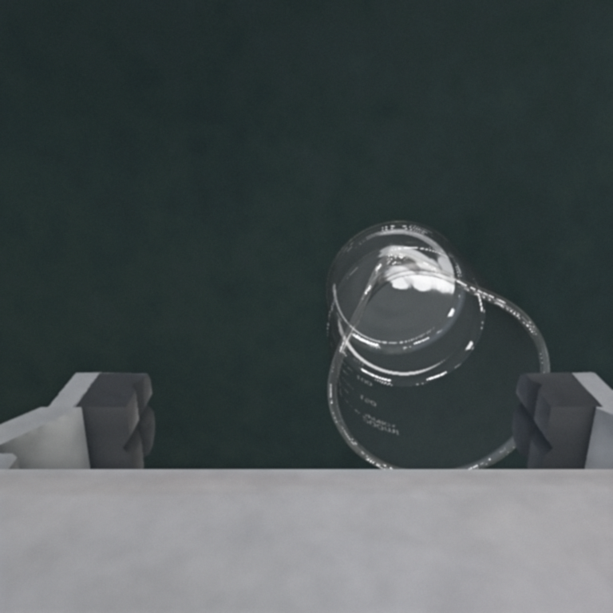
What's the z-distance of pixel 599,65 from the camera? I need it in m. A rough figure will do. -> 0.25 metres.
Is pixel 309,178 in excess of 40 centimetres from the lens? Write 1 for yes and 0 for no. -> 0
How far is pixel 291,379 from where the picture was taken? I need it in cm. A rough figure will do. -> 30 centimetres.
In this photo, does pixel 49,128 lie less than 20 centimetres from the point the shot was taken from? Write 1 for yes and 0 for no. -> 0
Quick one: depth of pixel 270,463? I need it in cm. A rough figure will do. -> 31 centimetres.
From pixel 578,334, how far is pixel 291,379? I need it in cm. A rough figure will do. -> 14 centimetres.
